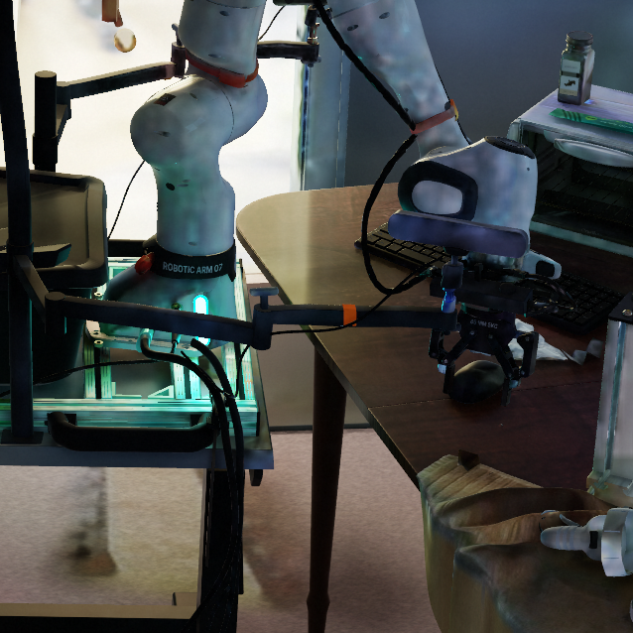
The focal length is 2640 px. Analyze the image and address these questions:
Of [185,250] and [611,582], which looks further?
[185,250]

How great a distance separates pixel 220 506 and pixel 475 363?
46.6 cm

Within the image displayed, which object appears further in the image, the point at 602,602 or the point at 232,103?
the point at 232,103

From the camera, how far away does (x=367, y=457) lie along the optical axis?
516.0cm

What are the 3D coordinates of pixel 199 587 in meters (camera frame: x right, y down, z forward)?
(-0.177, 0.413, 4.024)

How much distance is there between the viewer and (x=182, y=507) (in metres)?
4.95

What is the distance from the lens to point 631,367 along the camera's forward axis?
11.090ft

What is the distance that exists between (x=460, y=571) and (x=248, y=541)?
62.13 inches

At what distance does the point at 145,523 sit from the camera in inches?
192.67

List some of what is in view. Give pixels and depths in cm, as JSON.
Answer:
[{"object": "white vr controller", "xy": [608, 533], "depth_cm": 323.5}, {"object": "glass jar", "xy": [577, 83], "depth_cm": 420.3}]

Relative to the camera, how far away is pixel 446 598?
3401 millimetres

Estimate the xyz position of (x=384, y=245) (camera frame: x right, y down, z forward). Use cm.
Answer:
(10.7, -11.2, 415.3)

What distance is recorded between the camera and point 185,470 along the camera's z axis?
200.06 inches

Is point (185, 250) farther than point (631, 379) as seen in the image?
Yes

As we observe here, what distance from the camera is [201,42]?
11.795 feet

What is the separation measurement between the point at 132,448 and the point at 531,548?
0.58 metres

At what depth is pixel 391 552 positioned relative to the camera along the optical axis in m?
4.84

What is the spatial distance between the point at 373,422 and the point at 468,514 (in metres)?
0.33
